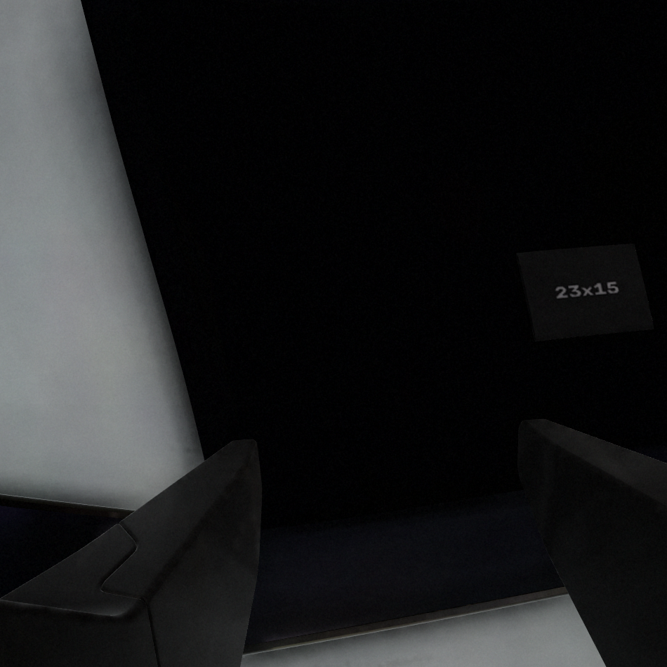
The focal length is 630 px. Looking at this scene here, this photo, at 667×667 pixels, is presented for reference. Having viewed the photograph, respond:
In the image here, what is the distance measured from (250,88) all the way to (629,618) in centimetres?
14.7

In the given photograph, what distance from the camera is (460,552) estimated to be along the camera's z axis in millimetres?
157

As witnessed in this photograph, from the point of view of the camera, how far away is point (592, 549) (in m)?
0.08

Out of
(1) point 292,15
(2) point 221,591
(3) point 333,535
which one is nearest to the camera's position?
(2) point 221,591

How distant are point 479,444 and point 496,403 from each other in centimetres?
1.2

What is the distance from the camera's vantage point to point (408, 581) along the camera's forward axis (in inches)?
6.05

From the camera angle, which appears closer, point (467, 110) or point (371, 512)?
point (371, 512)

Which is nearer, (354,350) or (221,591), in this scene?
(221,591)

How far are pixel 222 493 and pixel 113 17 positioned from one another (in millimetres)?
139

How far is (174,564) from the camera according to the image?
0.209ft

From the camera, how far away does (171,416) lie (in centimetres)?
16.1

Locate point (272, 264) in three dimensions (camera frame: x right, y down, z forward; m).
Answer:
(-0.016, -0.018, 0.162)

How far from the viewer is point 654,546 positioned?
7.1cm

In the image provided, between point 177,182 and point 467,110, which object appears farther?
point 467,110

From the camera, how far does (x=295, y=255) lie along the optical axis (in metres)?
0.16

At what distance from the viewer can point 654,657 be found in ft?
0.24

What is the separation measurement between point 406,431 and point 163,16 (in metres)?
0.13

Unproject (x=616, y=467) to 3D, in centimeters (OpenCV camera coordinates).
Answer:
(3.6, 1.7, 8.1)

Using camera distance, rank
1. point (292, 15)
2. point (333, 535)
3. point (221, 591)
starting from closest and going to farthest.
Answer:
point (221, 591) < point (333, 535) < point (292, 15)

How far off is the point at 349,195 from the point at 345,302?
0.03 m

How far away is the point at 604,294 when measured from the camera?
0.17 meters

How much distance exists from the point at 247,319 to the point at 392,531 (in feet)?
0.21

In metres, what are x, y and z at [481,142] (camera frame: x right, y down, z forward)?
(0.042, -0.054, 0.180)
